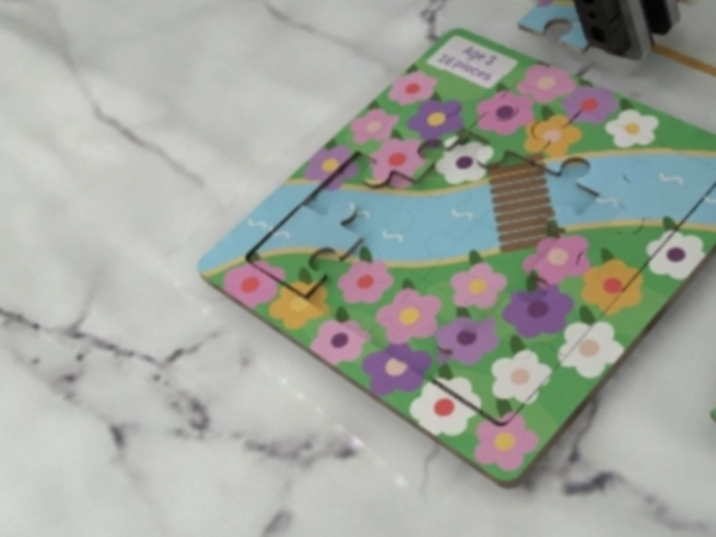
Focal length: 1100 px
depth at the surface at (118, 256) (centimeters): 42.3
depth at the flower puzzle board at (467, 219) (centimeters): 38.8
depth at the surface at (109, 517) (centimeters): 35.1
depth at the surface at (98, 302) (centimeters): 40.9
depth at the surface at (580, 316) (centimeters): 34.7
